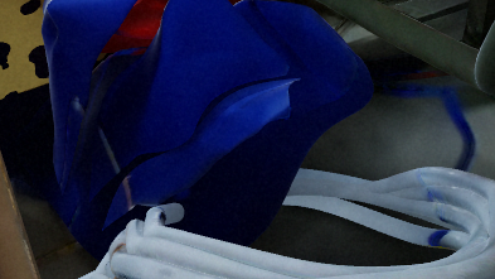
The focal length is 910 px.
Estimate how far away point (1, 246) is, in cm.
65.0
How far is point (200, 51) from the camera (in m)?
0.82
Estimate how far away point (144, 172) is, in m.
0.86
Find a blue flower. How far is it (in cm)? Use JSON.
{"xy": [198, 110], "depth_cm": 81.6}
